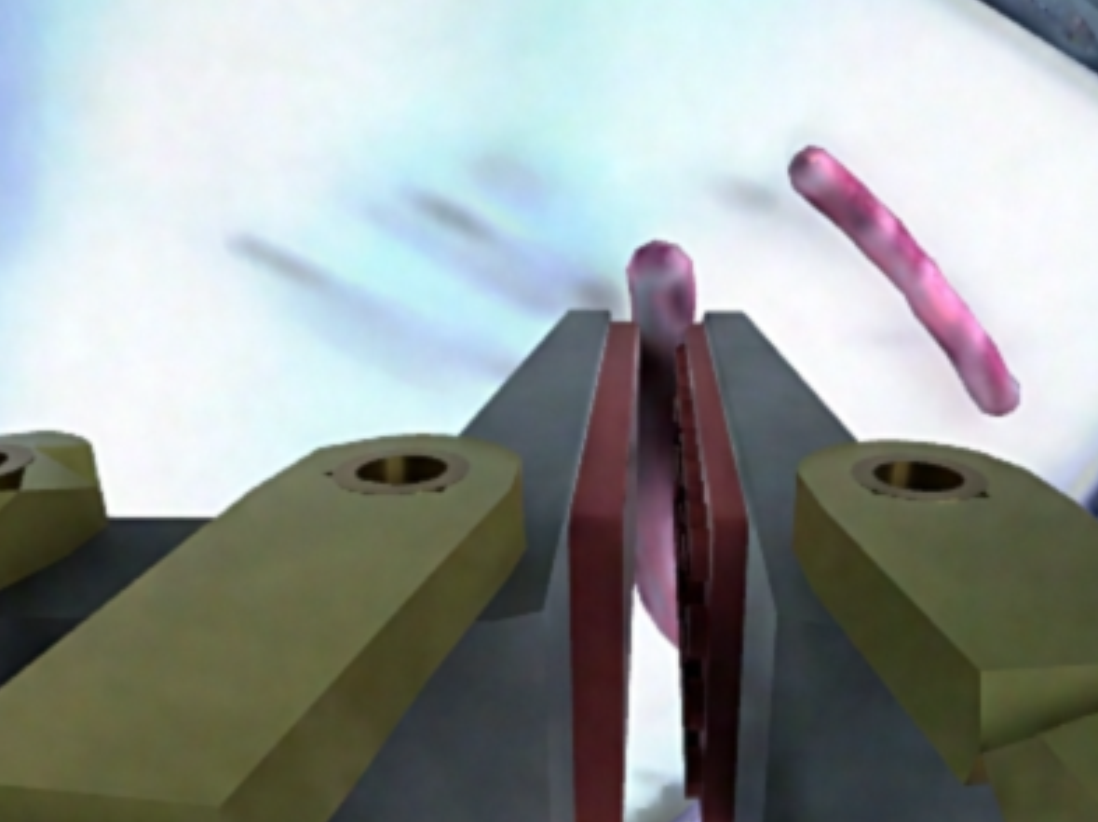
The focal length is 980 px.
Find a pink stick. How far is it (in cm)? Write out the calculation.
Position in the image: (942, 322)
Edge pixels: (802, 150), (1016, 406)
Span in the image = sqrt((1016 - 802)^2 + (406 - 150)^2) = 334 px
Actual span: about 4.7 cm
Distance = focal length * actual span / span in the image = 980 * 4.7 / 334 = 13.8 cm
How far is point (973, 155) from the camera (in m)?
0.13
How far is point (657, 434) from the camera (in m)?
0.10
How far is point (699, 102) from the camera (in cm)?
12.9
